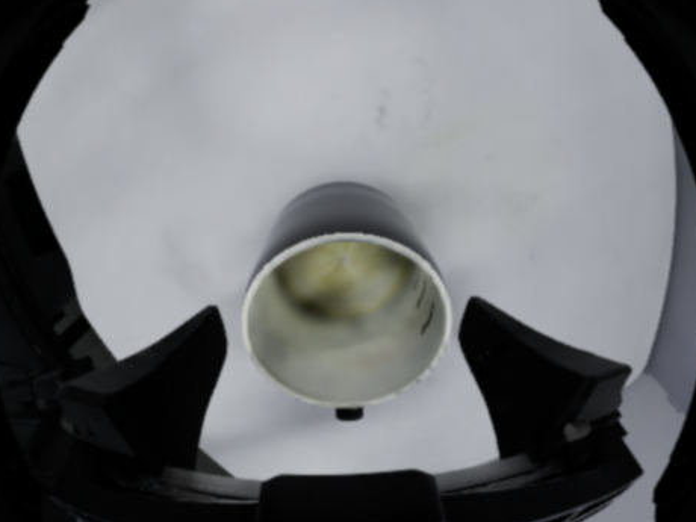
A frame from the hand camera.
From the camera's point of view, is the mug @ (329, 292) more than 0.1m away? (yes/no)
yes
the depth at the spot at pixel (174, 211), in meters?
0.181
quick q: the spot at pixel (206, 146) farther from cam than the spot at pixel (643, 347)? (yes/no)
no
Say the depth of the spot at pixel (527, 438). Use meters.
0.067
Which is the far one, the spot at pixel (416, 427) or the spot at pixel (303, 85)?
spot at pixel (416, 427)
Say the depth of the spot at pixel (477, 170). Use meters.
0.179
Using depth, how far is the spot at pixel (527, 438) from the mug @ (329, 292), in meters?
0.147
